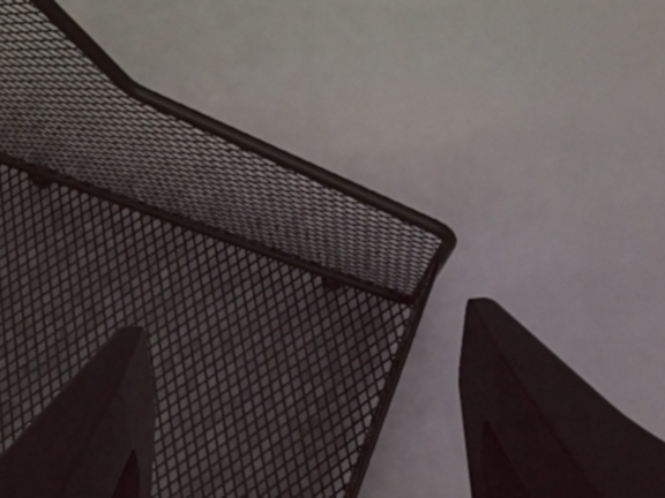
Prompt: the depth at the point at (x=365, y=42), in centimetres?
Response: 36.3

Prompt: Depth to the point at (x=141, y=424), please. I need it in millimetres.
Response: 112

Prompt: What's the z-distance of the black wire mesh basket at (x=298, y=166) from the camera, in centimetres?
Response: 24.6

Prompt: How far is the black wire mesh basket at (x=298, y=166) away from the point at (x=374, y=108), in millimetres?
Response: 113

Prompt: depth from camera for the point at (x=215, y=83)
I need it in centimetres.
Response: 35.6

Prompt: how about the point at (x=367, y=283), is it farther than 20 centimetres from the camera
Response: yes

